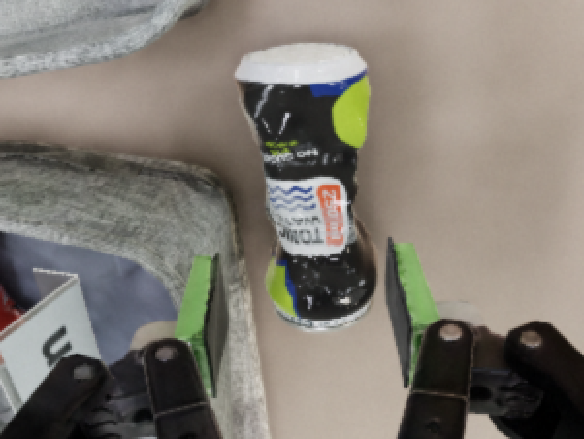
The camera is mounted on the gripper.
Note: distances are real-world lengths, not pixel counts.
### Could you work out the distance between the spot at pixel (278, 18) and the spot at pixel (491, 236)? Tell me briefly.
Straight line: 16.4 centimeters.

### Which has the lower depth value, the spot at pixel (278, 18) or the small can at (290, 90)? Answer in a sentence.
That would be the small can at (290, 90).

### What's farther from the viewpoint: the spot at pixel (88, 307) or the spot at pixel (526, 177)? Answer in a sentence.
The spot at pixel (88, 307) is deeper.

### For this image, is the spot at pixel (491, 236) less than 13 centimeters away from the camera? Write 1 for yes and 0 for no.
0

